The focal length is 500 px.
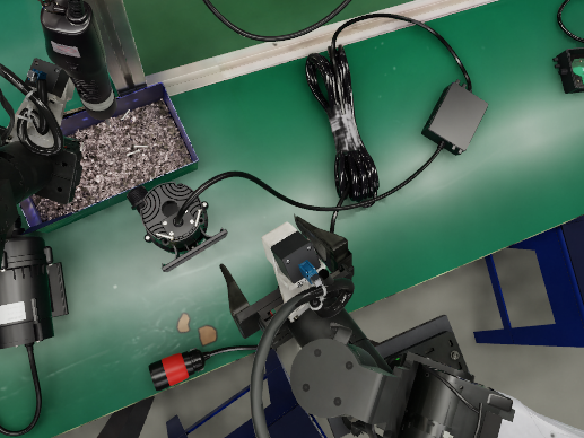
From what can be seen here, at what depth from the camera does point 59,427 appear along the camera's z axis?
0.655 metres

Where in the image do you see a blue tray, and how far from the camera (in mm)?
(28, 210), 642 mm

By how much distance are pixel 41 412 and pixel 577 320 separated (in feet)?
3.598

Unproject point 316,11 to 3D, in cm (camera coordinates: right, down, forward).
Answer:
(4.0, -33.3, 79.0)

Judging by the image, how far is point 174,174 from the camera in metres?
0.682

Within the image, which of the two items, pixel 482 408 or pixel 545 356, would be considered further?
pixel 545 356

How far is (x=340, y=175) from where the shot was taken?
71.3 cm

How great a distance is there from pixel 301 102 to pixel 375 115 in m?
0.120

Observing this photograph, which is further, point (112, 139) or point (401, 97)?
point (401, 97)

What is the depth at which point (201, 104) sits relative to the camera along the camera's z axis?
28.99 inches

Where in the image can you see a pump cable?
[205,186]

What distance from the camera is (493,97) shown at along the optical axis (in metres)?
0.822

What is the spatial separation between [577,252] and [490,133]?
506mm

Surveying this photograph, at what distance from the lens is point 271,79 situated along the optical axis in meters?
0.760

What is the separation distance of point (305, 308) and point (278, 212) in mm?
282

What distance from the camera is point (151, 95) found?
2.278 ft

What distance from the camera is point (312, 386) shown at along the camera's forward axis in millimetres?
382

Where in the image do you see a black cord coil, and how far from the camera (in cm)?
(365, 180), 70.7 cm

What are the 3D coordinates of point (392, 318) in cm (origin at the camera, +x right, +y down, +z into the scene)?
(30.3, 30.1, 151.9)

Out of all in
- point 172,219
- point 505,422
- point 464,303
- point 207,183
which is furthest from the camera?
point 464,303
